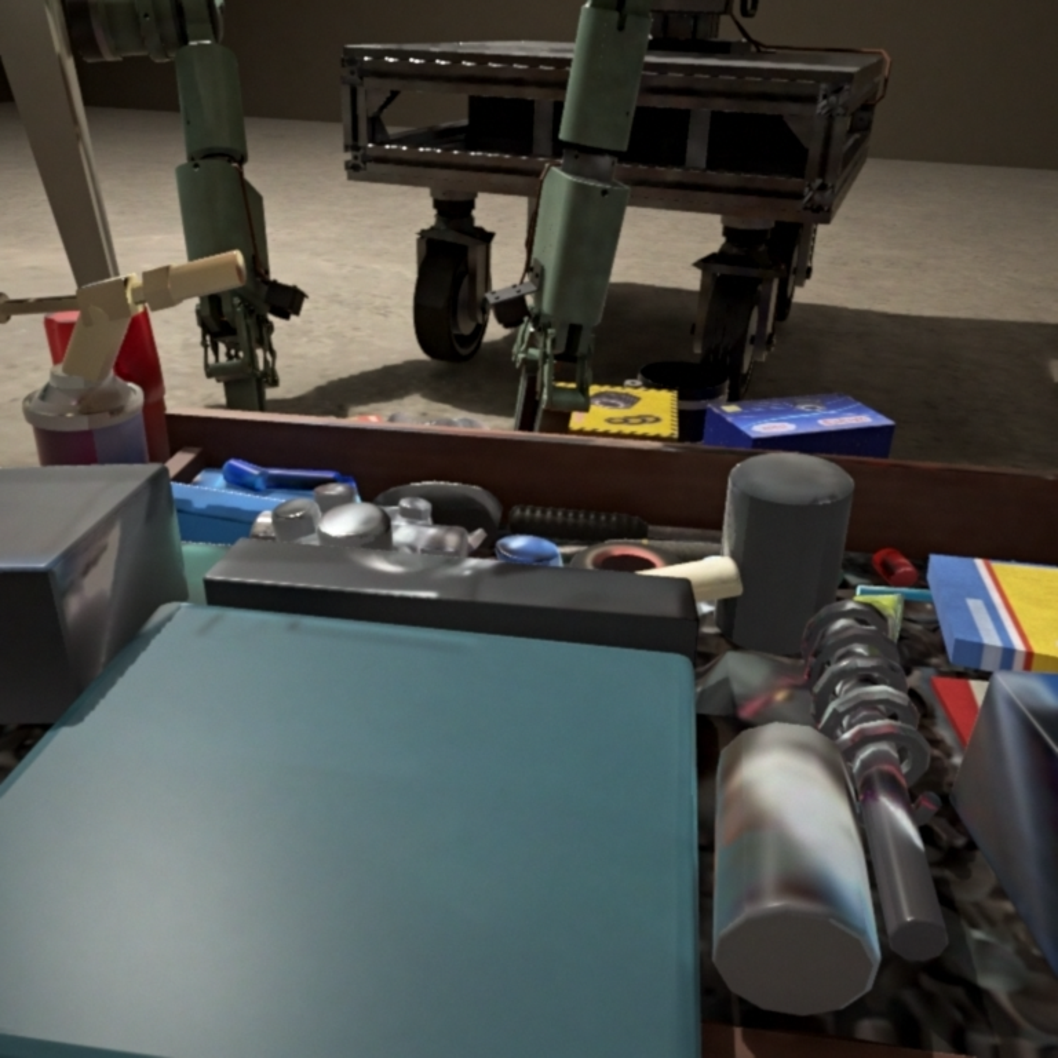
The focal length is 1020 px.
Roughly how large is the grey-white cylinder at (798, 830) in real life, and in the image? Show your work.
Actual span ~ 9.5 cm
Endpoints: (795, 1013), (800, 726)
Span in the image = sqrt((800 - 795)**2 + (1013 - 726)**2) = 287 px
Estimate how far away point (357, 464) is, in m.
0.693
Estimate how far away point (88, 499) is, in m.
0.450
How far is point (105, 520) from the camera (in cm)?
43.4
